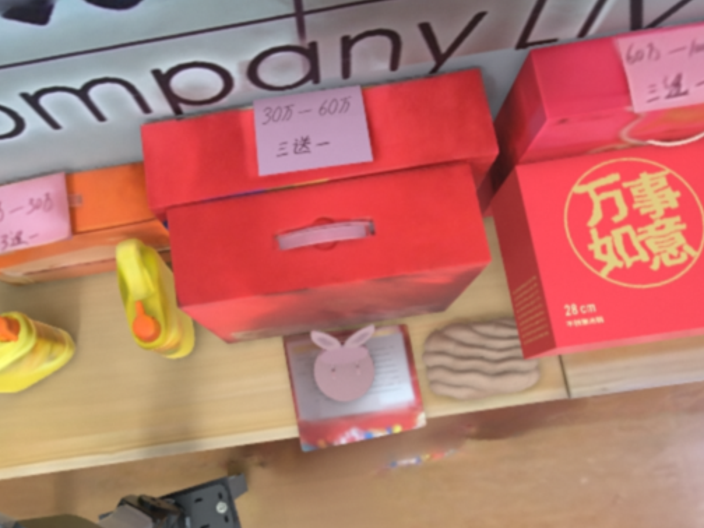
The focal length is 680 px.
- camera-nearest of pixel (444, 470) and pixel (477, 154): pixel (477, 154)
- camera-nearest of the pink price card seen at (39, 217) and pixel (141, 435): pink price card seen at (39, 217)
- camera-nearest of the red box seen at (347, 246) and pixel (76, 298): red box seen at (347, 246)
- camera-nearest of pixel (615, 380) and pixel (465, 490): pixel (615, 380)
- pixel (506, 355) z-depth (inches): 41.9
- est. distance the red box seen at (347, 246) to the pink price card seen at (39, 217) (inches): 16.7
